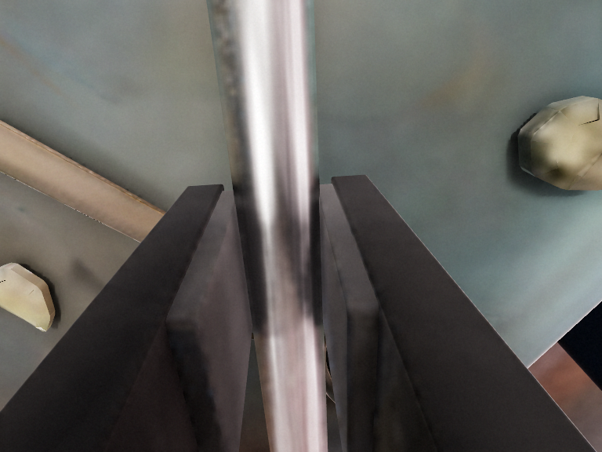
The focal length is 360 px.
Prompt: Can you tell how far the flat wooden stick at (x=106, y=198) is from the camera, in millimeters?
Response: The depth is 105 mm.

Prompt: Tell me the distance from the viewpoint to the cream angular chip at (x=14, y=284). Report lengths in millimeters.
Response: Its depth is about 118 mm.

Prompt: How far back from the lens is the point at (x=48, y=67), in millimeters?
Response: 97 mm from the camera.

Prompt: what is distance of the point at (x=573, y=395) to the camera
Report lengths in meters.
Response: Looks like 1.012 m.

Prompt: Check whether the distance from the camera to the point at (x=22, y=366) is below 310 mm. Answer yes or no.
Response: yes

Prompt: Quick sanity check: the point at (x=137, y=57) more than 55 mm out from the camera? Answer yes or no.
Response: yes

